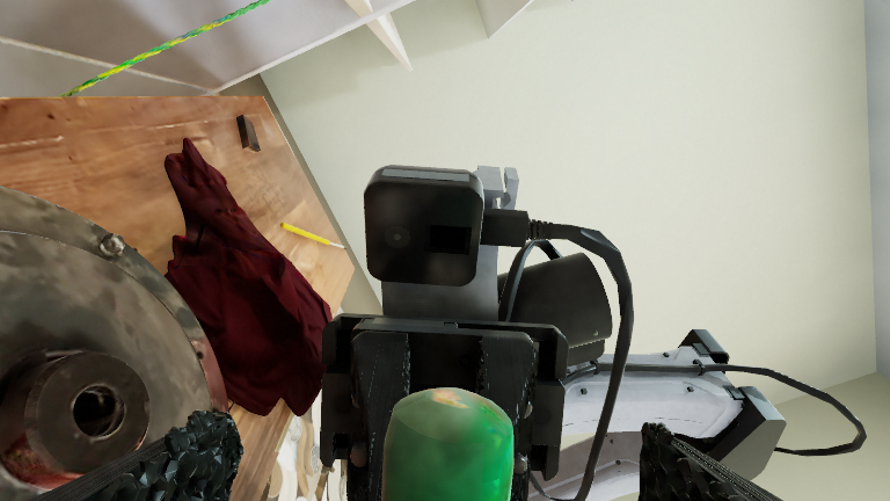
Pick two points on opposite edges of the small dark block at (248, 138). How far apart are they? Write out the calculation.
Actual size ≈ 5.1 cm
Edge pixels: (242, 115), (252, 153)
Size in pixels = sqrt((252 - 242)^2 + (153 - 115)^2) = 39 px
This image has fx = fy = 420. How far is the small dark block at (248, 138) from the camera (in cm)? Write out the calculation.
Depth = focal length * actual size / size in pixels = 420 * 5.1 / 39 = 54.9 cm
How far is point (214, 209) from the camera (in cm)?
43.1
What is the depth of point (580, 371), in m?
0.308
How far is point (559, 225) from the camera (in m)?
0.160
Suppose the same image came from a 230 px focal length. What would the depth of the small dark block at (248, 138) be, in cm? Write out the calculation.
Depth = focal length * actual size / size in pixels = 230 * 5.1 / 39 = 30.1 cm
